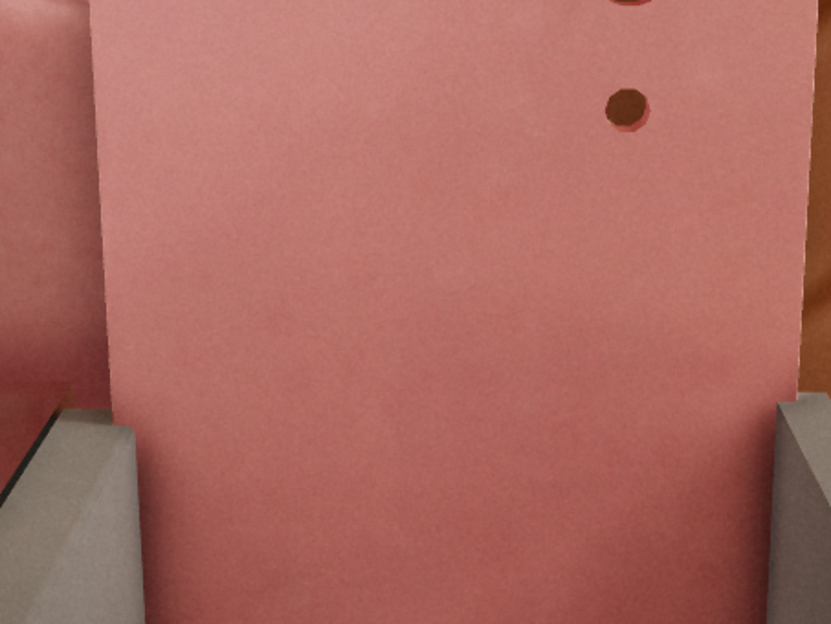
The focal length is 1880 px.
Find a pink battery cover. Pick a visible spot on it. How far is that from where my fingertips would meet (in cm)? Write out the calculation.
Where the fingertips would meet: pixel (452, 573), depth ≈ 7.4 cm
Pink battery cover: pixel (307, 305), depth ≈ 6.8 cm
Ahead = object depth - fingertip depth = 6.8 - 7.4 = -0.6 cm
Right of the fingertips ≈ -0.5 cm
Down from the fingertips ≈ -1.0 cm
Distance = √(ahead² + right² + down²) = √((-0.6)² + (-0.5)² + (-1.0)²) = 1.3 cm
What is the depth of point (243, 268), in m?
0.068
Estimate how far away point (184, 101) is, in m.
0.066
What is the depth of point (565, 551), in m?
0.071
